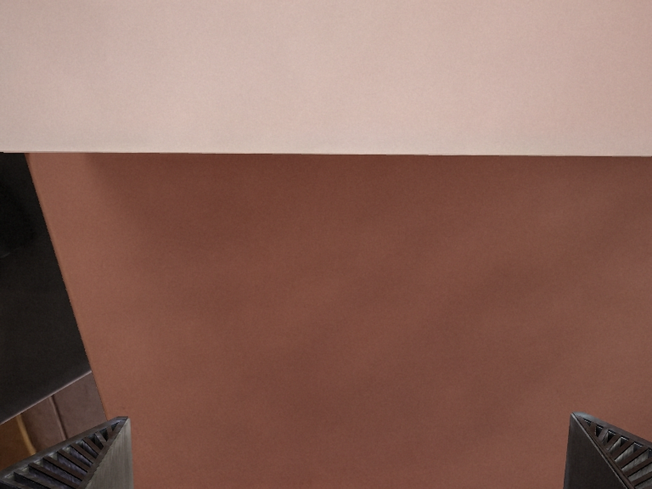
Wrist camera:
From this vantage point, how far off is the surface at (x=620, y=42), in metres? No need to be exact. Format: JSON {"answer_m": 0.23}
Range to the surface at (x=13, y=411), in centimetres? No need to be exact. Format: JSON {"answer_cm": 116}
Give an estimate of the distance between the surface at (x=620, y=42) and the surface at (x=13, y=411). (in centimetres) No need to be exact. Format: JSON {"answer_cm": 113}
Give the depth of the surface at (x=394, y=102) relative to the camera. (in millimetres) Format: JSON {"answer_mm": 237}
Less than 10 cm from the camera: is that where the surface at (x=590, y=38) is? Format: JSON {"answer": false}
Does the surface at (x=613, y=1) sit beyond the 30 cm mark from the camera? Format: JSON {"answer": false}
